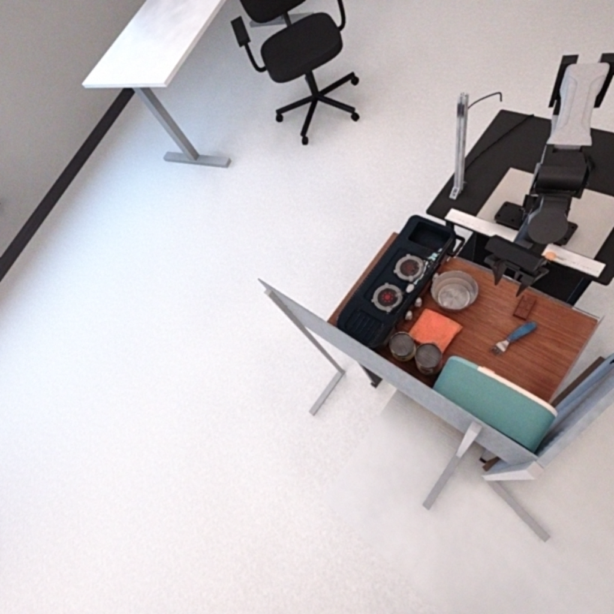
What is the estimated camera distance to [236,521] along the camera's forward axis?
1687mm

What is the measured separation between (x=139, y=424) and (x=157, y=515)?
1.593 ft

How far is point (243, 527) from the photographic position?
1666 millimetres

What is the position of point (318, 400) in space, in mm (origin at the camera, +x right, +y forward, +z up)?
(56, 1775, -446)

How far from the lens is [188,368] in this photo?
2.110 meters

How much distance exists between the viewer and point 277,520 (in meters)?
1.634

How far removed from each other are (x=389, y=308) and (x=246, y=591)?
1383mm

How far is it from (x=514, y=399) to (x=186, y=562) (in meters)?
1.651

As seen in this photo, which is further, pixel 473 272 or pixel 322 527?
pixel 322 527

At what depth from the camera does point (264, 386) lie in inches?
75.40

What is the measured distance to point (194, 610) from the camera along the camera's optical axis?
1.592m

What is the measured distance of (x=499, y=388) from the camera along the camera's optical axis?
78.5 cm

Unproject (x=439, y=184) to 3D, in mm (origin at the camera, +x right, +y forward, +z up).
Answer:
(743, 2078, 683)

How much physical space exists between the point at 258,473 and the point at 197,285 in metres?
1.193

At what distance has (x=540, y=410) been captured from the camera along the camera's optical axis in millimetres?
746

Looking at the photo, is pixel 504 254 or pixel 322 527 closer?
pixel 504 254

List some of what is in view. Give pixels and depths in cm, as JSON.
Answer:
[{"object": "silver metal pot", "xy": [456, 293], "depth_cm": 105.4}, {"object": "blue handled utensil", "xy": [499, 346], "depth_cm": 96.0}, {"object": "black toy stove", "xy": [373, 320], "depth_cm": 105.7}, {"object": "tomato sauce can", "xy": [430, 355], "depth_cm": 93.5}]

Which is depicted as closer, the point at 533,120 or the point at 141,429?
the point at 533,120
